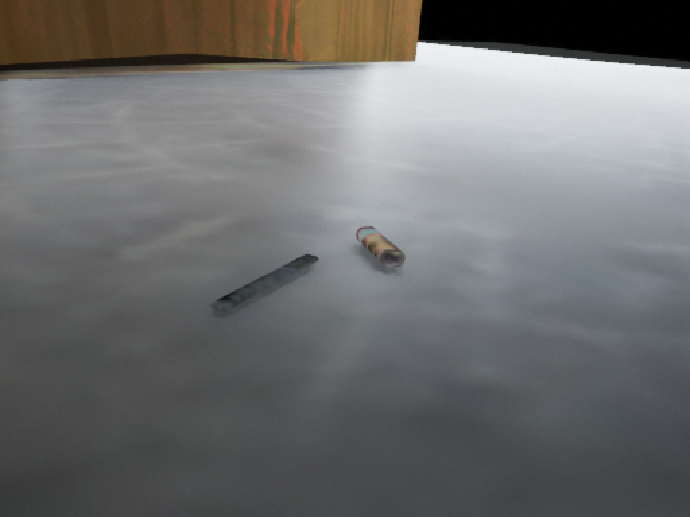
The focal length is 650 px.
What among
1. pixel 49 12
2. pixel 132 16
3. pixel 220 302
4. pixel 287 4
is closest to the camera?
pixel 220 302

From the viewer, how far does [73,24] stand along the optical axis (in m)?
0.989

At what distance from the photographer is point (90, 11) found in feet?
3.285

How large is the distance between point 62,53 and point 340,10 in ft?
2.070

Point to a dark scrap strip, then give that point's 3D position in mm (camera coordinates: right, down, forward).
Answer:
(275, 276), at (-34, 9, 315)

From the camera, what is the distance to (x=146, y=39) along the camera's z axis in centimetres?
108.5

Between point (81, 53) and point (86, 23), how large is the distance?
0.046m

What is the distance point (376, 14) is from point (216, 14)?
467 mm

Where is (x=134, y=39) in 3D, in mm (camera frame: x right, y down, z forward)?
(-347, -361, 1069)

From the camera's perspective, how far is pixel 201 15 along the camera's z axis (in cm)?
114.6

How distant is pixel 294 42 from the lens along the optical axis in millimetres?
1337

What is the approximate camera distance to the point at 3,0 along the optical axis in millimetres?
909

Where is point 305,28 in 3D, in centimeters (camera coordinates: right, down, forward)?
(-8.2, -47.6, 134.7)

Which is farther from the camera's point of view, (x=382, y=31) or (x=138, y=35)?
(x=382, y=31)

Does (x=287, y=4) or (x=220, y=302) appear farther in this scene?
(x=287, y=4)

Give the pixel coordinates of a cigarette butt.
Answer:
(373, 237)

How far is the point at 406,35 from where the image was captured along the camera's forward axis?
161.2 cm

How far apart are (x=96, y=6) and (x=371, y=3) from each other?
67.3 centimetres

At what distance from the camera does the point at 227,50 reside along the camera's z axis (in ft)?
3.987
